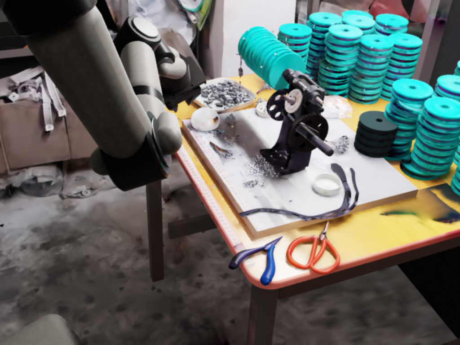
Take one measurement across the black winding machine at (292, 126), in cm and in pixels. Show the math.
Actual span ≈ 19.5 cm
Edges: (285, 69), (299, 171)
Apparent span = √((299 - 285)² + (171 - 69)²) = 103 px
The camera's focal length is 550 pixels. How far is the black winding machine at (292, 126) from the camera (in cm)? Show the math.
Depth = focal length · actual span / apparent span = 550 · 19.5 / 103 = 104.1 cm
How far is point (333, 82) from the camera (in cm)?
132.2
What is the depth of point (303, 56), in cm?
133.5
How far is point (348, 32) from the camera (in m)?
1.271
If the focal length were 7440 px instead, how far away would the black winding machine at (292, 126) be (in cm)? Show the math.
Depth = focal length · actual span / apparent span = 7440 · 19.5 / 103 = 1408.5 cm
